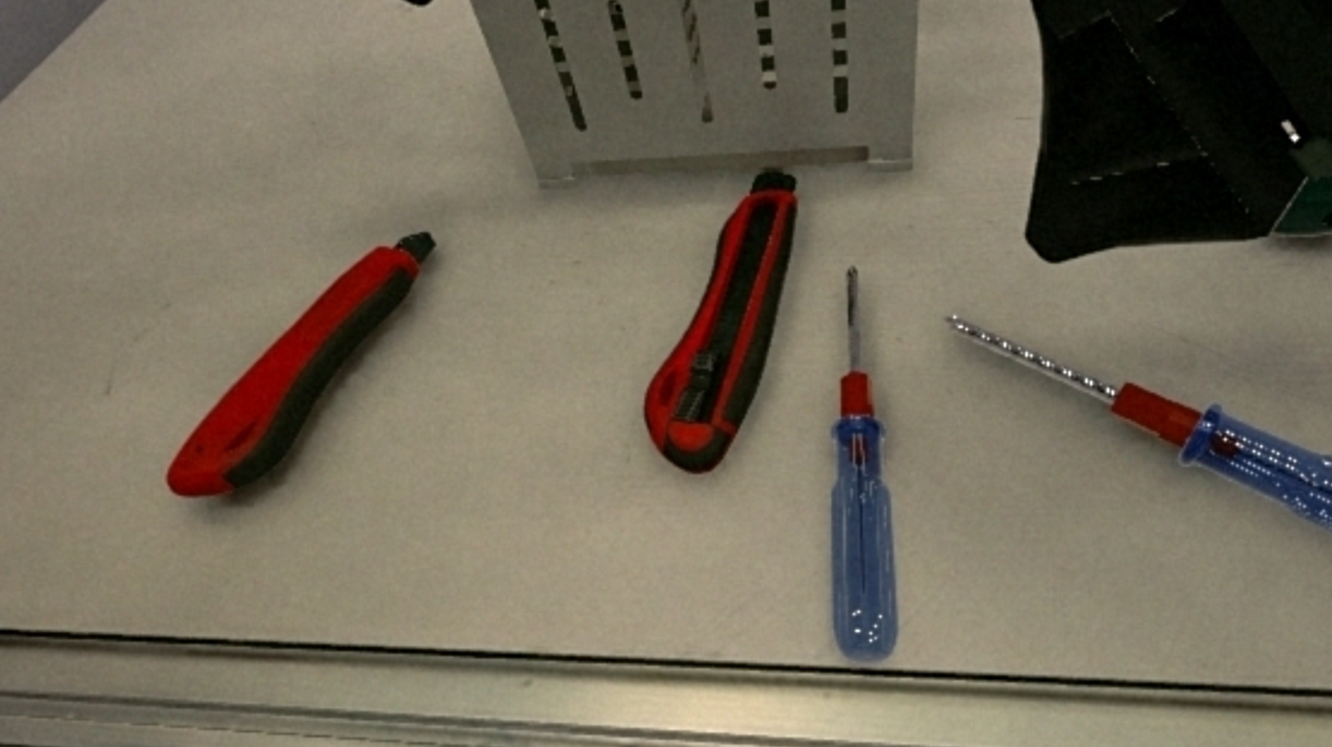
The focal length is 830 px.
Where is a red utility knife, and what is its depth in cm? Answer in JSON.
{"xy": [267, 436], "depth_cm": 33.1}
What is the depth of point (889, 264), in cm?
36.4
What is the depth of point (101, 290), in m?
0.45
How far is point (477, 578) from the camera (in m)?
0.30
